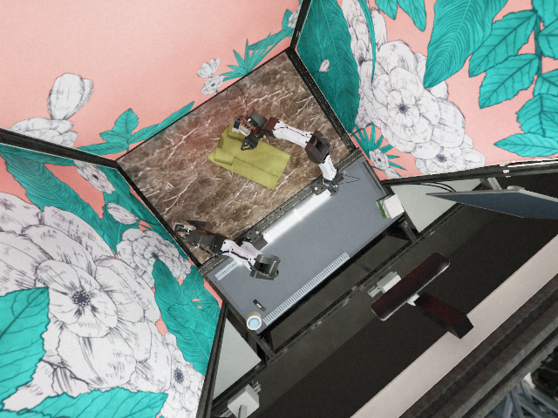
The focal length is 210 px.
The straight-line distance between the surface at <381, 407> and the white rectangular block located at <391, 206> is 1125 millimetres.
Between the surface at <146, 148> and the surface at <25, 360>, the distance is 1012 millimetres.
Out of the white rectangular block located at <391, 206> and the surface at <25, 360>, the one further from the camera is the white rectangular block located at <391, 206>.
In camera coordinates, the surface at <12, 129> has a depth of 629 millimetres.
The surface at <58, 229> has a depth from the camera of 591 millimetres.
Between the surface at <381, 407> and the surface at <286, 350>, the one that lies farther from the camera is the surface at <286, 350>.
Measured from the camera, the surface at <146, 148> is 1145 millimetres away.
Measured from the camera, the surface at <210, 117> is 1187 millimetres away.
